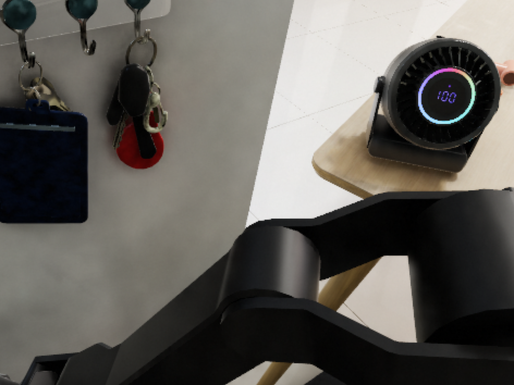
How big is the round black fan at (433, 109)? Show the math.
Physical size ~ 18.6 cm
Edge pixels: (422, 166), (447, 38)
Apparent size = sqrt((447 - 422)**2 + (166 - 38)**2) = 130 px
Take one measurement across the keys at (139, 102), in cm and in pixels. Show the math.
Physical size ~ 4.3 cm
Edge pixels: (107, 108), (159, 99)
Apparent size = sqrt((159 - 107)**2 + (108 - 99)**2) = 53 px
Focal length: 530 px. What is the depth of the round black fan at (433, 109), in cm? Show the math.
Depth = focal length * physical size / apparent size = 530 * 18.6 / 130 = 75.8 cm
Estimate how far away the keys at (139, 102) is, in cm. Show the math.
Depth = focal length * physical size / apparent size = 530 * 4.3 / 53 = 43.0 cm
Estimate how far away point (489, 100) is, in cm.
72.3
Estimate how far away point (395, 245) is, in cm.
24.5
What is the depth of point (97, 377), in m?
0.299
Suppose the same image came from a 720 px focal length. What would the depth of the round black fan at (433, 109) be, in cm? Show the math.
Depth = focal length * physical size / apparent size = 720 * 18.6 / 130 = 103.0 cm
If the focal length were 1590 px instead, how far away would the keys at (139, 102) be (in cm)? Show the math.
Depth = focal length * physical size / apparent size = 1590 * 4.3 / 53 = 129.0 cm
